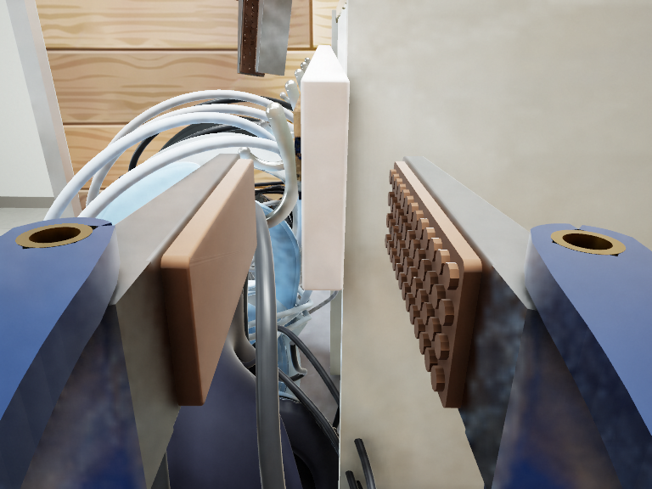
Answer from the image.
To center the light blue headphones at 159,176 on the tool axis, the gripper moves 8.2cm left and 2.7cm down.
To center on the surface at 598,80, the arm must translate right.
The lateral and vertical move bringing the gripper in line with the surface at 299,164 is 0.6cm left and 0.1cm up.
